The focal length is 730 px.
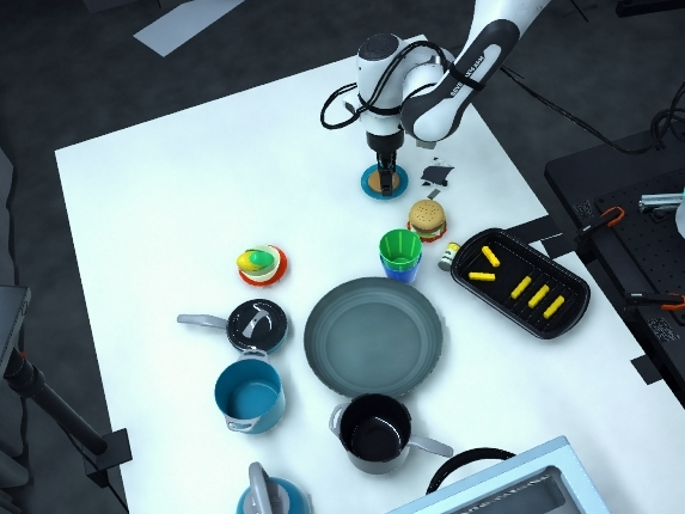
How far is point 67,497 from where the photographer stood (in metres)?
1.994

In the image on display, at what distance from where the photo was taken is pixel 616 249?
140.5cm

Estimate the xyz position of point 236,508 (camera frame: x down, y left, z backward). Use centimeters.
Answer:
(41.1, 17.4, -120.5)

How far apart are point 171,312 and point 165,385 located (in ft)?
0.498

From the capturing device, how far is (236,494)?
1.218 m

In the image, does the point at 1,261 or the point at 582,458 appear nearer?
the point at 582,458

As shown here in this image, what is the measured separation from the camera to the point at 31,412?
2.141 metres

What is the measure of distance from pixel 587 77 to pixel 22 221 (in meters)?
2.089

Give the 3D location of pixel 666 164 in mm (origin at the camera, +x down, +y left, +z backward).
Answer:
(-191, -669, -1508)

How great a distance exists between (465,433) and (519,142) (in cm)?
154.6

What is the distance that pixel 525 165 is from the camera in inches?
98.47

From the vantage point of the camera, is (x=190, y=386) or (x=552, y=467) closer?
(x=552, y=467)

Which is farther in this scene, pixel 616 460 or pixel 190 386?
pixel 190 386

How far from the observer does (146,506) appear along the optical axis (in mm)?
1219

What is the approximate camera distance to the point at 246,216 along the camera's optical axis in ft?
5.043

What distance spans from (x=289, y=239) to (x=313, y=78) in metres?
0.469

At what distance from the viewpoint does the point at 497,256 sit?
56.30 inches

